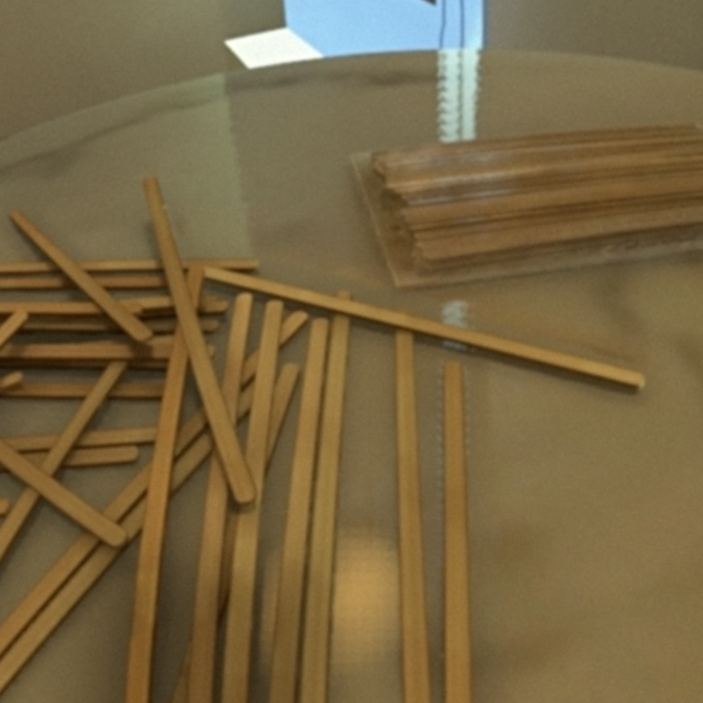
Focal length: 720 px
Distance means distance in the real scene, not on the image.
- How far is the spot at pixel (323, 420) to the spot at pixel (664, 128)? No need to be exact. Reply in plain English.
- The distance separating the spot at pixel (323, 420) and the spot at pixel (664, 128) is roughly 19 centimeters.
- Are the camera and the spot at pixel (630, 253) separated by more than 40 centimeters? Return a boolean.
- False
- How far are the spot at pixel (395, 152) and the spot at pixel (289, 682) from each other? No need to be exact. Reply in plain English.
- The distance separating the spot at pixel (395, 152) and the spot at pixel (289, 682) is roughly 19 centimeters.
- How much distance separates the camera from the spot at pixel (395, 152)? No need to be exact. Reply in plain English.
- The camera is separated from the spot at pixel (395, 152) by 25 centimeters.
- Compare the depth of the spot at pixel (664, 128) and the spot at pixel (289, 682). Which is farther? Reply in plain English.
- Of the spot at pixel (664, 128) and the spot at pixel (289, 682), the more distant from the viewpoint is the spot at pixel (664, 128).
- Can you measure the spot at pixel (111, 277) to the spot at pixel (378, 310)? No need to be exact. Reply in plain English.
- Straight-line distance, the spot at pixel (111, 277) to the spot at pixel (378, 310): 9 centimeters.
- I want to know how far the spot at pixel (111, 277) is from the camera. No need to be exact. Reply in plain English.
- The spot at pixel (111, 277) has a depth from the camera of 22 centimeters.
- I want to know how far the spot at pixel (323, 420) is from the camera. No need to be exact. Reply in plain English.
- In camera coordinates, the spot at pixel (323, 420) has a depth of 17 centimeters.
